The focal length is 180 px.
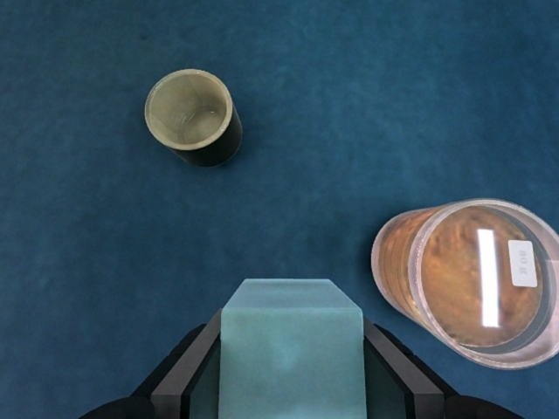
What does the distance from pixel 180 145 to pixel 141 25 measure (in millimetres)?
164

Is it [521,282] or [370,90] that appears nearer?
[521,282]

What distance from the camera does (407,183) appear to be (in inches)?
5.97

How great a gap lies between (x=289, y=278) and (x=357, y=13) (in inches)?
10.09

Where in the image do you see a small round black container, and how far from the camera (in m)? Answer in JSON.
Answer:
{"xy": [202, 130], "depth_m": 0.147}

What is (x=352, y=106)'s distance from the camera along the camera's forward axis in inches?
6.32

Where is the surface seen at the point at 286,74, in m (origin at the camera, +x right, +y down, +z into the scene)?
(0.006, -0.125, 0.165)

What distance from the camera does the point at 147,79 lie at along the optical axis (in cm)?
16.4

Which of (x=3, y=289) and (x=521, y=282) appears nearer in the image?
(x=521, y=282)

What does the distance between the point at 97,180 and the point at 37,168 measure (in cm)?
5.3

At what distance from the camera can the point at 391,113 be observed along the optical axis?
160 millimetres

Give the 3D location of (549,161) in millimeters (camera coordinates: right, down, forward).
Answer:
(234, -41, 154)

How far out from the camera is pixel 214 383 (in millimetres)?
40

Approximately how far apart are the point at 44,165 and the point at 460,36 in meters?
0.397

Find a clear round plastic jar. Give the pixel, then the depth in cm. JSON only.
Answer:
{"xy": [433, 276], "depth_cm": 9.5}

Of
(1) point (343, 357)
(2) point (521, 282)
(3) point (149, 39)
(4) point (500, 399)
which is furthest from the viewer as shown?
(3) point (149, 39)

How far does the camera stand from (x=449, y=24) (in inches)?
6.75

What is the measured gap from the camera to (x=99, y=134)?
0.516 ft

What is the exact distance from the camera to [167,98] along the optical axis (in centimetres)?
12.8
